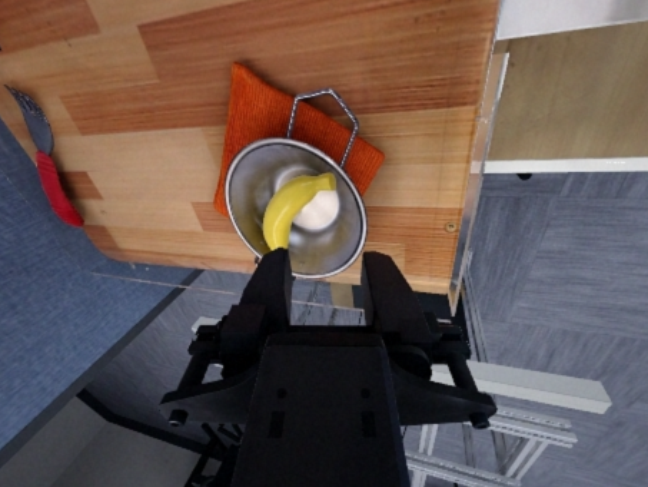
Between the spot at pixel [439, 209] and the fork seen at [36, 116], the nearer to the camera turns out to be the spot at pixel [439, 209].
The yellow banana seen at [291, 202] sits 17.1 cm from the camera.
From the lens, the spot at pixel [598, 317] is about 82.1 cm away.
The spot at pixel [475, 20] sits 11.7 cm from the camera.
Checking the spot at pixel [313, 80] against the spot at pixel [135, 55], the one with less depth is the spot at pixel [313, 80].
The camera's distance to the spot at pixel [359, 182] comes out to 17.2 cm.
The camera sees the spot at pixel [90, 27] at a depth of 17.5 cm.
